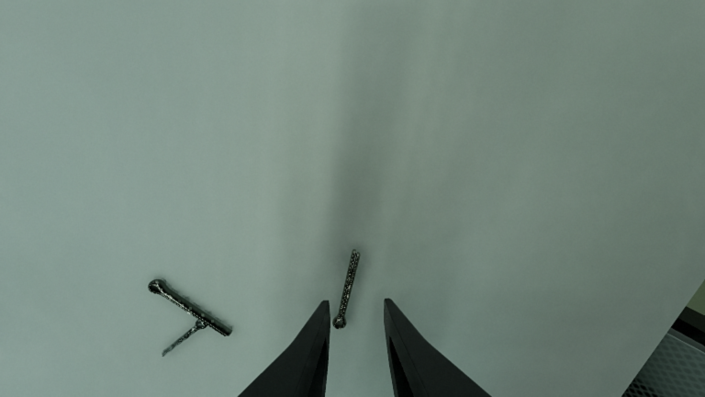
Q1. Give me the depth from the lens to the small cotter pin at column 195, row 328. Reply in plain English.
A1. I'd estimate 12.9 cm.

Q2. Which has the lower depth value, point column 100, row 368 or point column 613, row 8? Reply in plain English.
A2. That's point column 613, row 8.

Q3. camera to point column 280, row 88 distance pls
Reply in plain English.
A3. That's 9.3 cm.

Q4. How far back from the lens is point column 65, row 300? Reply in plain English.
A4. Point column 65, row 300 sits about 12.5 cm away.

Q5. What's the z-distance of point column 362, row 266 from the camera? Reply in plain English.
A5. Roughly 11.8 cm from the viewpoint.

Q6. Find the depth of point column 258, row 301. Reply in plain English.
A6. 12.5 cm, roughly.

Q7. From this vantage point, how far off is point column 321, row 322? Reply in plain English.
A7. The camera is 7.8 cm from point column 321, row 322.

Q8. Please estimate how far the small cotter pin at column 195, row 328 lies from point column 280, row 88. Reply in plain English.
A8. About 14.8 cm apart.

